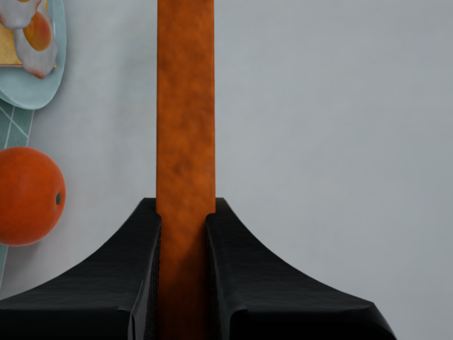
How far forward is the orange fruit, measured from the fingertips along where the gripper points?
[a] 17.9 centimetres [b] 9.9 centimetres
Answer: a
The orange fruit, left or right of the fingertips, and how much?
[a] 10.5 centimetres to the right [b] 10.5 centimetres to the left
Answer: b
